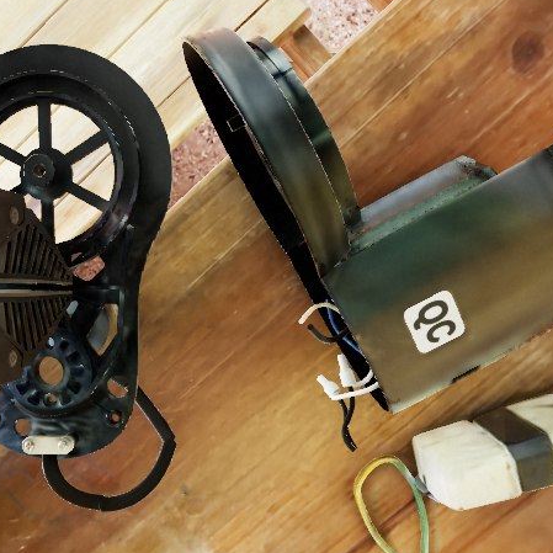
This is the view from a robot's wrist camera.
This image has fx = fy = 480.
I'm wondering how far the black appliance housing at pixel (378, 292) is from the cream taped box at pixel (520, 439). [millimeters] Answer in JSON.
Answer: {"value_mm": 118}
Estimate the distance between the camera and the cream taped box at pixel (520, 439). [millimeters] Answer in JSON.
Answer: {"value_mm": 250}
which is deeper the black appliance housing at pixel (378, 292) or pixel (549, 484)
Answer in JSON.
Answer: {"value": "pixel (549, 484)"}
